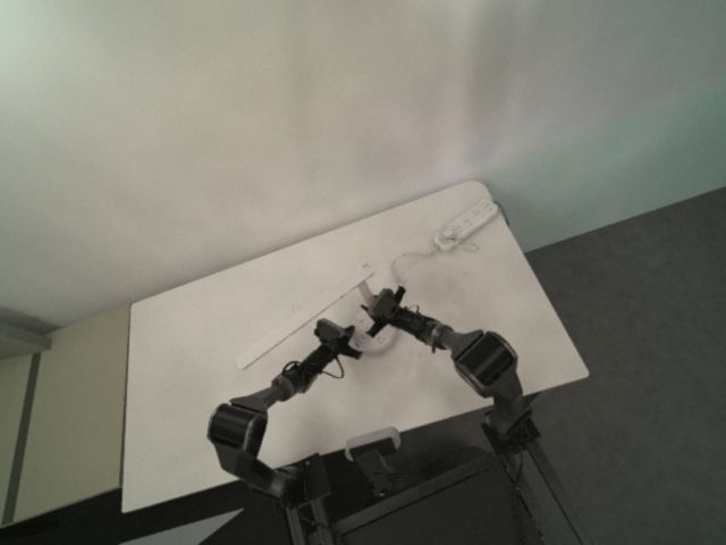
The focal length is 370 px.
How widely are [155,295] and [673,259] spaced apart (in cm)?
234.1

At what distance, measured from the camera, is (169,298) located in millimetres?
1437

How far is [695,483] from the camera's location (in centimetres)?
140.7

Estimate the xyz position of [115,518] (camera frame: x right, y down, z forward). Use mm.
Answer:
(-775, 768, 1164)

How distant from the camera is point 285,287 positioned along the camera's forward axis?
4.385ft

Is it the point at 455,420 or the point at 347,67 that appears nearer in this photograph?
the point at 347,67

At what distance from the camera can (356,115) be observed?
103.3 centimetres

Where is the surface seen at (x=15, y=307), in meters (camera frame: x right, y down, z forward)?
(-1.274, 0.127, 1.364)

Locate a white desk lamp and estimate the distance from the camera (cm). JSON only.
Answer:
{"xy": [294, 321], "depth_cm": 87.7}

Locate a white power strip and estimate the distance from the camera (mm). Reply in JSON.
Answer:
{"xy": [465, 219], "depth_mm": 1263}

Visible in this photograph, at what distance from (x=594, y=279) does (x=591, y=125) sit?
851 mm

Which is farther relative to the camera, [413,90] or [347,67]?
[413,90]

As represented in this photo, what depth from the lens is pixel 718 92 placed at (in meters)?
1.31

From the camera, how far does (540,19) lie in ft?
3.05

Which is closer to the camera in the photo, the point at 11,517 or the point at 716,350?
the point at 11,517

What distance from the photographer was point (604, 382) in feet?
5.35

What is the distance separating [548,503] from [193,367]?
1460mm

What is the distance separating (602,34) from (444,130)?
1.539ft

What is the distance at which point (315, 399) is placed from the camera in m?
1.13
